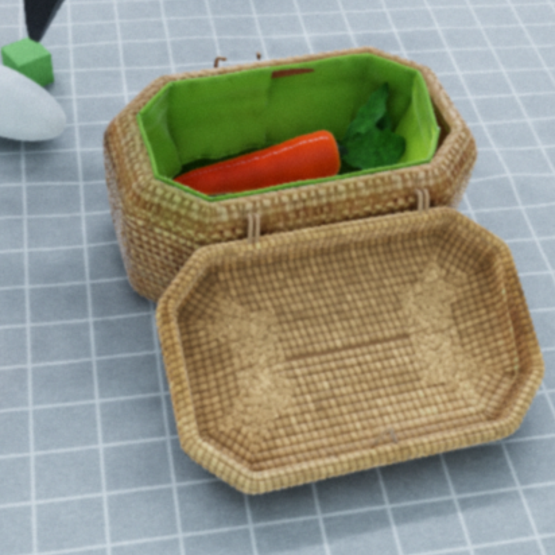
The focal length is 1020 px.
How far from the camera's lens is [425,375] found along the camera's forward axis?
74.1cm

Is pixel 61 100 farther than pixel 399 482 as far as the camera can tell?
Yes

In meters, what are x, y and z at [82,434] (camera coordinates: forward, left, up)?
(0.724, 0.136, -0.110)

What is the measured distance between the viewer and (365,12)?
3.555ft

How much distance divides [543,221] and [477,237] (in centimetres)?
17.1

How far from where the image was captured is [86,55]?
0.996m

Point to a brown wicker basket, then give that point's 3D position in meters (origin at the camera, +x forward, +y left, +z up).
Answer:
[307,379], at (0.726, -0.021, -0.072)

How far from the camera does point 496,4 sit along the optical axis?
1.112m

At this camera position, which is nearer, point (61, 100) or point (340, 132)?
point (340, 132)

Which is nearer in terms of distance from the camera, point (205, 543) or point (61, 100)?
point (205, 543)

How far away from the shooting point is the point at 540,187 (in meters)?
0.922

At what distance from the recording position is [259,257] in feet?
2.416

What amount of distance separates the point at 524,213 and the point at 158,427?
384mm

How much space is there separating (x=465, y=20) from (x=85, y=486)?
659 millimetres

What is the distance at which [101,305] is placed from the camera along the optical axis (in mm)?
800

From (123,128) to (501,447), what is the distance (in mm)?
365

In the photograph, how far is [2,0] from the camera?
41.28 inches

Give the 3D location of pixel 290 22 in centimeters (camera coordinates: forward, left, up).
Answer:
(106.2, -1.3, 26.7)
